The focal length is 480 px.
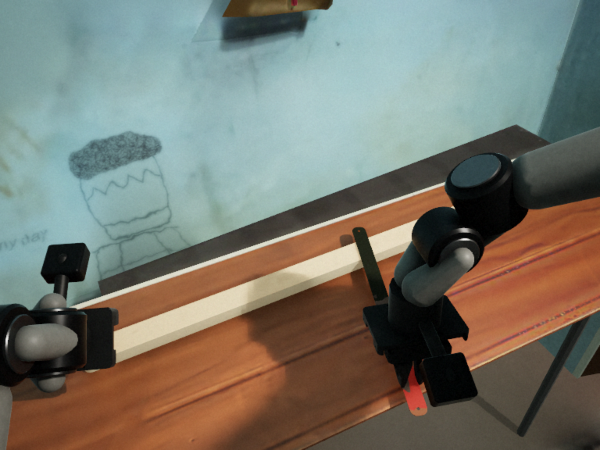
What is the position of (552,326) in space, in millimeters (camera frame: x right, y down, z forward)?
(349, 140, 659)

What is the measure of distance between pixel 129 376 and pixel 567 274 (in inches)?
25.31

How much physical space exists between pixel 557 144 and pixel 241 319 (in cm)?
44.8

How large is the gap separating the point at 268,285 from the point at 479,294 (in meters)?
0.307

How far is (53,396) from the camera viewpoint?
0.598 m

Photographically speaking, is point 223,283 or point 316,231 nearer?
point 223,283

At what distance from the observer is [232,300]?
666 mm

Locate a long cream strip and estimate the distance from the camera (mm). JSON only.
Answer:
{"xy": [233, 301], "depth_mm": 665}

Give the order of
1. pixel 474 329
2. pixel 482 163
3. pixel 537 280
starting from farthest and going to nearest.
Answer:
1. pixel 537 280
2. pixel 474 329
3. pixel 482 163

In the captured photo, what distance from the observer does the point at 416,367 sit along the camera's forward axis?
577 millimetres

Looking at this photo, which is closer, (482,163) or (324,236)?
(482,163)

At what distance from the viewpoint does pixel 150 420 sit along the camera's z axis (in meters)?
0.576

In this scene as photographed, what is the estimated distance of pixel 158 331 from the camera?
0.634 meters

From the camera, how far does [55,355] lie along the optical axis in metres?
0.397

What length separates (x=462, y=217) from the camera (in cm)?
46.5

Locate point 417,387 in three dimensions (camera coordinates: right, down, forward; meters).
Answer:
(0.142, 0.196, 0.578)

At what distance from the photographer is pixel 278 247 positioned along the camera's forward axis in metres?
0.762

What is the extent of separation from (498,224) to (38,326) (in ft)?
1.334
